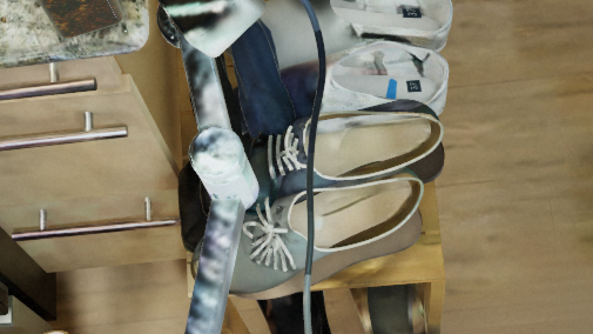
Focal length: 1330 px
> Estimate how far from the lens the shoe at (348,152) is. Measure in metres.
The shoe at (348,152) sits about 1.42 metres away.
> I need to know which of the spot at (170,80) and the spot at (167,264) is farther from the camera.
The spot at (167,264) is deeper.
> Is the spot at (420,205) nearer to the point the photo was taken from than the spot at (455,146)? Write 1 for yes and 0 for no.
1
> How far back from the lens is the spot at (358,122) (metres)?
Close to 1.43 metres.
